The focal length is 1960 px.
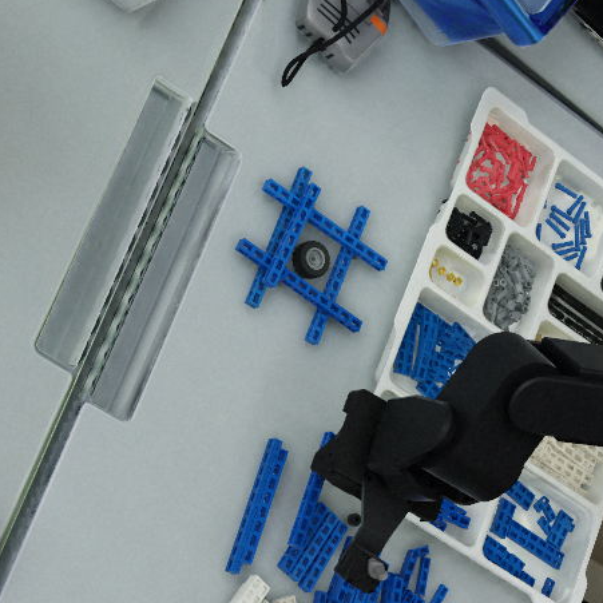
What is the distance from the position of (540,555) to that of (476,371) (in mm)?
355

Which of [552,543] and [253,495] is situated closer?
[253,495]

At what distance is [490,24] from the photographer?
1610 millimetres

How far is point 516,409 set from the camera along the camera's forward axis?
134.2 centimetres

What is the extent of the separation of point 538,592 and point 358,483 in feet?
0.92

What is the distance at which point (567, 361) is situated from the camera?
1.38 metres

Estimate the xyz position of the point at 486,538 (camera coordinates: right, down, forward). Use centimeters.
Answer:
(15.5, 19.9, 165.0)

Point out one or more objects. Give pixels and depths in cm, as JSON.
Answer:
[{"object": "white sorting tray", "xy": [575, 177], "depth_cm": 174.8}]

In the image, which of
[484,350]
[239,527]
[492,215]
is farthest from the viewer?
[492,215]

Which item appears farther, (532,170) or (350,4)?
(532,170)

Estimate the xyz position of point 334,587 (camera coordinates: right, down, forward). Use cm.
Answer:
(2.7, 22.7, 155.4)

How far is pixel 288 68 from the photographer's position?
1581 millimetres

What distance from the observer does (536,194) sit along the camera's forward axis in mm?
1711

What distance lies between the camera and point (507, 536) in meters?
1.66

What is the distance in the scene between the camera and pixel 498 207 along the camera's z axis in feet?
5.59

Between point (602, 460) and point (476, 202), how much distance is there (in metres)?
0.26

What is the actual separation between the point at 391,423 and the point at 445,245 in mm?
271

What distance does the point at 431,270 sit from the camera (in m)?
1.66
